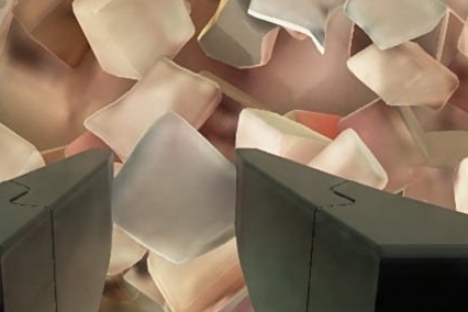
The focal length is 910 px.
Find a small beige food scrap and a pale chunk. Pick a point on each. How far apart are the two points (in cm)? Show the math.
Small beige food scrap: at (240, 46), depth: about 23.6 cm
Pale chunk: at (164, 205), depth: about 15.2 cm
Offset in the image plane: about 3.6 cm
Depth offset = 23.6 - 15.2 = 8.4 cm
Total distance = sqrt(offset in the image plane^2 + depth offset^2) = sqrt(3.6^2 + 8.4^2) = 9.1 cm
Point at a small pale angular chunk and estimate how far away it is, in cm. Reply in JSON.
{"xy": [408, 13], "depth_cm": 20.9}
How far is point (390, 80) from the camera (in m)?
0.22
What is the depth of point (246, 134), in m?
0.21
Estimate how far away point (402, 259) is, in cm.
8.5
